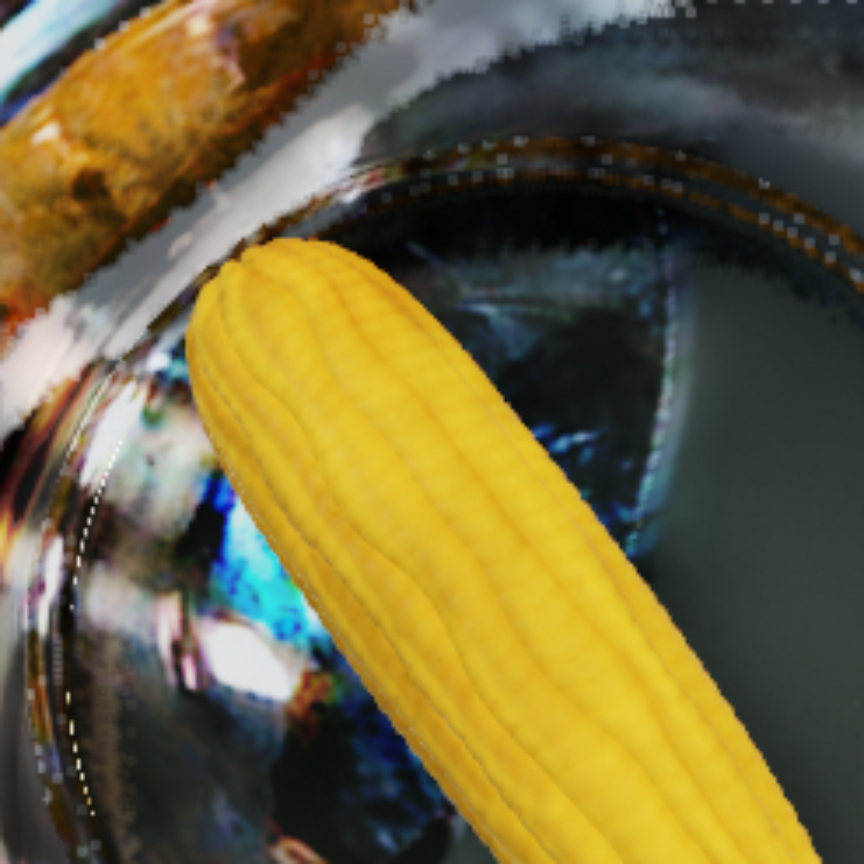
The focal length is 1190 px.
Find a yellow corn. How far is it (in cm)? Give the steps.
Position in the image: (449, 470)
Opposite edges: (374, 699), (604, 529)
Size in pixels = sqrt((604 - 374)^2 + (699 - 529)^2) = 286 px
Actual size ≈ 5.0 cm
Distance from the camera = focal length * actual size / size in pixels = 1190 * 5.0 / 286 = 20.8 cm
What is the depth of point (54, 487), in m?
0.267
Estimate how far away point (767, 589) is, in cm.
23.6
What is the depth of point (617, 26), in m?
0.218
